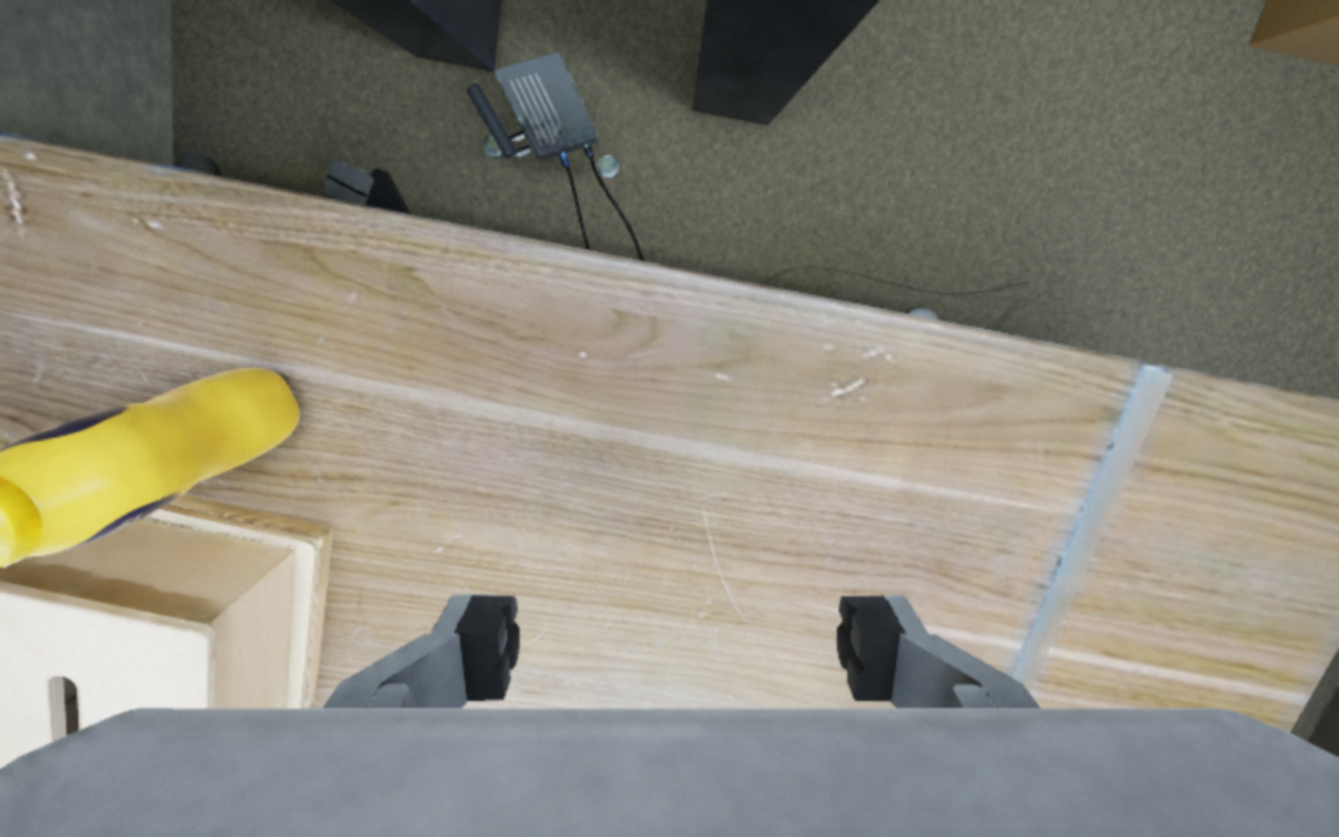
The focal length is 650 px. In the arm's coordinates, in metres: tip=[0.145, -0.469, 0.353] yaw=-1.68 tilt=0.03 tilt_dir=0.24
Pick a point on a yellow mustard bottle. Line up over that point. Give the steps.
Yellow mustard bottle: at (101, 490)
Going straight down, the gripper lands at: (677, 371)
Error right in the image ≈ -0.263 m
Error up in the image ≈ -0.023 m
Image right, in the arm's axes = (cos(yaw), sin(yaw)) = (cos(-1.68), sin(-1.68)) = (-0.109, -0.994)
Image up, in the arm's axes = (-sin(yaw), cos(yaw)) = (0.994, -0.109)
Move = error right * image right + error up * image up = -0.263 * (-0.109, -0.994) + (-0.023) * (0.994, -0.109) = (0.006, 0.264) m
Goal = tip + move = (0.145, -0.469) + (0.006, 0.264) = (0.151, -0.205) m
Distance to move = sqrt(0.006^2 + 0.264^2) = 0.264 m
Lined up already (within 0.02 m)? 0.264 >= 0.02, so no
